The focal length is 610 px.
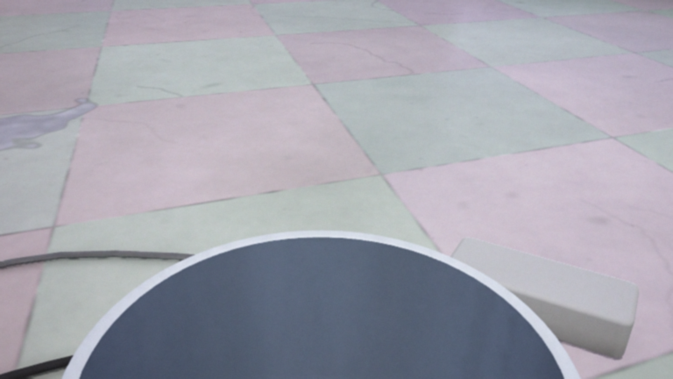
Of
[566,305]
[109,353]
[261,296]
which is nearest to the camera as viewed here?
[109,353]

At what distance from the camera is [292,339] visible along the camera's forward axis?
0.10 m

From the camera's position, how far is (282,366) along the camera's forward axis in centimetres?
10.8

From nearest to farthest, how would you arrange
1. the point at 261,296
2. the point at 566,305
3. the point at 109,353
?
the point at 109,353
the point at 261,296
the point at 566,305

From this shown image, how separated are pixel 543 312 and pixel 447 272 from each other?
12.98 inches

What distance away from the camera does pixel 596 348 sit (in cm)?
38.4

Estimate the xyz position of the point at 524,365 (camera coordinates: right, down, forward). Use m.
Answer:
(0.025, 0.024, 0.082)

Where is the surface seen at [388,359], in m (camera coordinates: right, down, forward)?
(0.009, 0.029, 0.105)

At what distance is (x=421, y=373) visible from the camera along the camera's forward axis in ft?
0.34

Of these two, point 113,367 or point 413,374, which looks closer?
point 113,367

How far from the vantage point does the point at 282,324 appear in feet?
0.34

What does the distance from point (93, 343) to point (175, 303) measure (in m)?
0.02

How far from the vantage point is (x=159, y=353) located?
89 millimetres

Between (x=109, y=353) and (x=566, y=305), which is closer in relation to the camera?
(x=109, y=353)

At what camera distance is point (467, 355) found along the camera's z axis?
94 millimetres

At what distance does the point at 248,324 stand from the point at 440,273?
1.29 inches

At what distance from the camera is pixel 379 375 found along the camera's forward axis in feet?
0.35

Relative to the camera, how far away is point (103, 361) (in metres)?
0.08

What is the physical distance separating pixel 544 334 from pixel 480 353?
0.02m

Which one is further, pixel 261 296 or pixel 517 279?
pixel 517 279

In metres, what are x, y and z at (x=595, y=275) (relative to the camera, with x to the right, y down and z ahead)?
(0.175, 0.058, 0.411)
